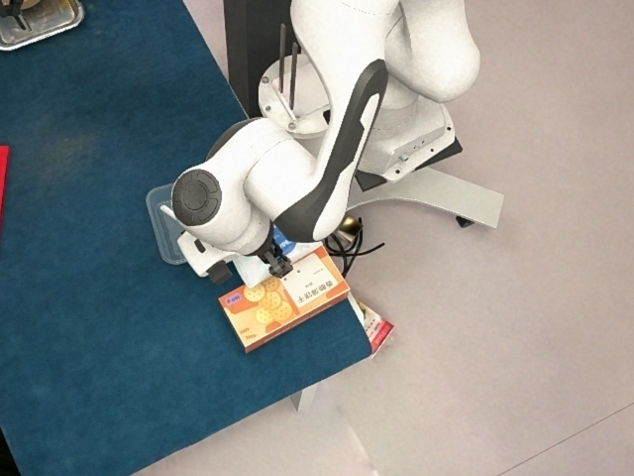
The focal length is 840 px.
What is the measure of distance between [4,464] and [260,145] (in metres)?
1.093

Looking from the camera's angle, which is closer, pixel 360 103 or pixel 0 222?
pixel 360 103

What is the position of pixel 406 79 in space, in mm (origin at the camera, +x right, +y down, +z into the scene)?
(128, -226, 1202)

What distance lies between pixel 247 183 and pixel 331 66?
20.0 centimetres

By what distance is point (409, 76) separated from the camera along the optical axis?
1193 millimetres

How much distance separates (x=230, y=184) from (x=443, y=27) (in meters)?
0.371

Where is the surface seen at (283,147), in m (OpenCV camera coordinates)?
(-0.041, -0.112, 1.038)

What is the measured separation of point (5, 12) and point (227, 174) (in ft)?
1.974

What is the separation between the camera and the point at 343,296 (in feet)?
4.622

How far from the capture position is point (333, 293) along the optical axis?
4.555 ft

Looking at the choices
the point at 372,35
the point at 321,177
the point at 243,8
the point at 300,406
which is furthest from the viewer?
the point at 300,406

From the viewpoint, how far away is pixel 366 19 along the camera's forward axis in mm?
898

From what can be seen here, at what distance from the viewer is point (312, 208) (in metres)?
1.005

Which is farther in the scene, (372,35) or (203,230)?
(203,230)

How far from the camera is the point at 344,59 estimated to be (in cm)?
91.6

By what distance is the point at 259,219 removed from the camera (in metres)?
1.117

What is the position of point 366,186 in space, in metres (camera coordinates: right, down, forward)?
(0.088, -0.091, 1.501)

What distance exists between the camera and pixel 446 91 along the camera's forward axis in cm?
118.4

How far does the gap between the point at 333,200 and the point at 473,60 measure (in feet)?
1.074

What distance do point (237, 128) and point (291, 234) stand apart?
153mm

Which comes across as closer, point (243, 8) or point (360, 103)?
point (360, 103)

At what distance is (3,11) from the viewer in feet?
4.446

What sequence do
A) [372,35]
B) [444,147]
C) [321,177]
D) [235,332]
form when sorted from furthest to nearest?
[444,147] → [235,332] → [321,177] → [372,35]
